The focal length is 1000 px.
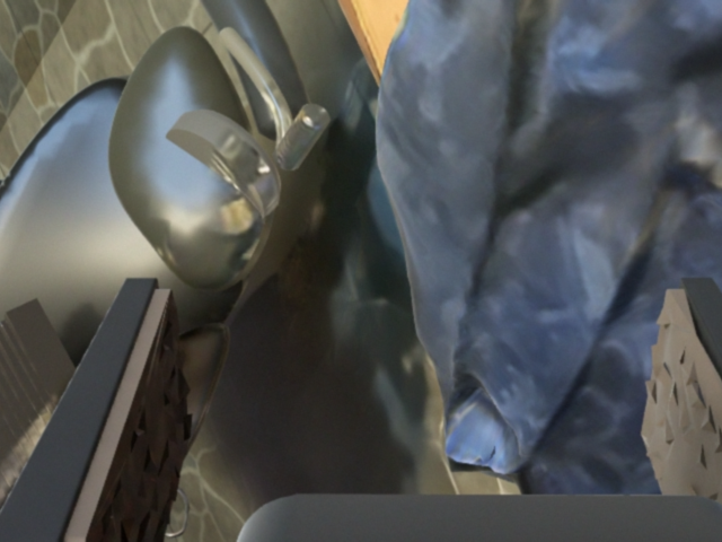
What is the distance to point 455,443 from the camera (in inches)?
11.59

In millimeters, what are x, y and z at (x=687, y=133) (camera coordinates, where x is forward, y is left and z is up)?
(211, -69, 29)

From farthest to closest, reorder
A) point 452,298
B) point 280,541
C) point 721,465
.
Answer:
1. point 452,298
2. point 721,465
3. point 280,541

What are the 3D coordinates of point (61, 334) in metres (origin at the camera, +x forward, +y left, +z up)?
(0.815, 0.243, -0.052)

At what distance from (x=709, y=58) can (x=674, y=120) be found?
0.62 inches

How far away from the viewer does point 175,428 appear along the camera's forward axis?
12.7 cm

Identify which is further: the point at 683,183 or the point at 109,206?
the point at 109,206

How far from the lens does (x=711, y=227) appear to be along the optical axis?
8.38 inches

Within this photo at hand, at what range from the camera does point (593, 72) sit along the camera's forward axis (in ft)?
0.687

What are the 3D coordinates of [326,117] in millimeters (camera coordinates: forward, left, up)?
(723, 25, 111)

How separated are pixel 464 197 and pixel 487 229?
0.010m

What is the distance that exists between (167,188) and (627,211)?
562 mm

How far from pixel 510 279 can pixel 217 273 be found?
52.6 centimetres

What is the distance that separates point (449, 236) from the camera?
0.249 m

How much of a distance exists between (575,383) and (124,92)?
60.7cm

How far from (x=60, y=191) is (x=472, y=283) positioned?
62.9 cm

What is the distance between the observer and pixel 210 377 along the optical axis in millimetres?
794

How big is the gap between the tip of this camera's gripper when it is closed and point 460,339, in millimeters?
133

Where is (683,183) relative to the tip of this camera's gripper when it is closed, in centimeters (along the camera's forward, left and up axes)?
(7.9, -6.2, 3.1)

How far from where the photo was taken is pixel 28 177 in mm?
813

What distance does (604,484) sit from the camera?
258 millimetres

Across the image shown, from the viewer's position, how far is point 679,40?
20.2 cm

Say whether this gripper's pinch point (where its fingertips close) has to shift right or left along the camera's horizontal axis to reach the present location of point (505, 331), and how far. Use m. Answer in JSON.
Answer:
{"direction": "right", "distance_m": 0.030}

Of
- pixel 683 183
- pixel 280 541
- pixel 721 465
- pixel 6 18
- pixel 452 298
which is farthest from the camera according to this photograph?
pixel 6 18

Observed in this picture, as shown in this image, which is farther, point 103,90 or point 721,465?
point 103,90

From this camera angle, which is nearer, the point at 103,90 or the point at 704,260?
the point at 704,260

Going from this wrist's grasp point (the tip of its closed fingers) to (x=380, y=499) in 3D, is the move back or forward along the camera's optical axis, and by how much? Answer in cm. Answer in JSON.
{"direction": "back", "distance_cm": 8.9}
